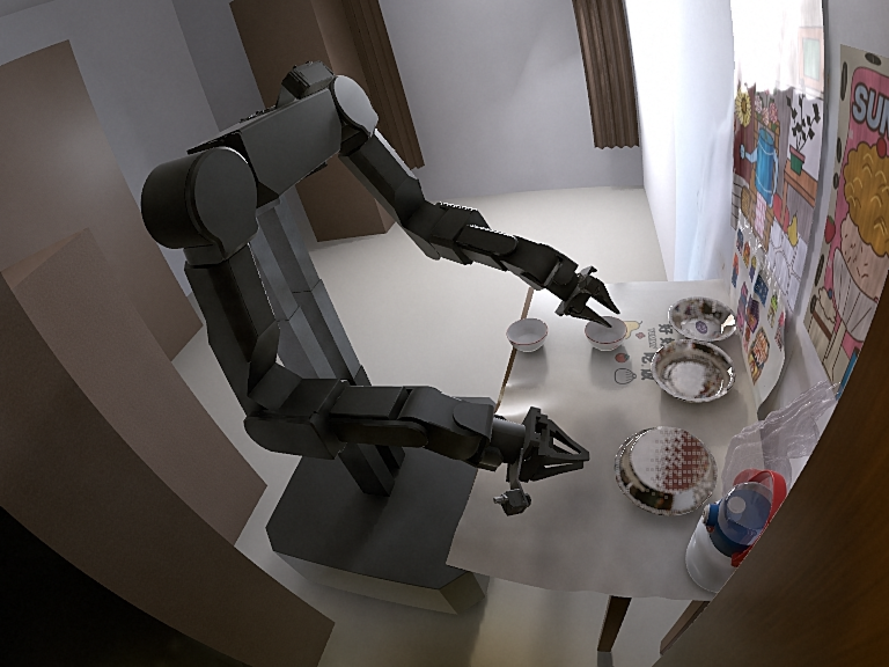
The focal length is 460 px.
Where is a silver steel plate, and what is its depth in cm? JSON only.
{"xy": [692, 383], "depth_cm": 73.2}
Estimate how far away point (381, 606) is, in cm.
112.5
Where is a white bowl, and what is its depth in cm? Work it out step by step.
Pixel: (521, 335)
Endpoints: (507, 335), (547, 335)
Size in the image = 547 − 507 = 40 px
True size ≈ 8.4 cm
Depth = focal length × true size / size in the image = 460 × 8.4 / 40 = 96.6 cm
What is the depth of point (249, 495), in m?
1.477
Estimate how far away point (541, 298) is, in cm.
104.7
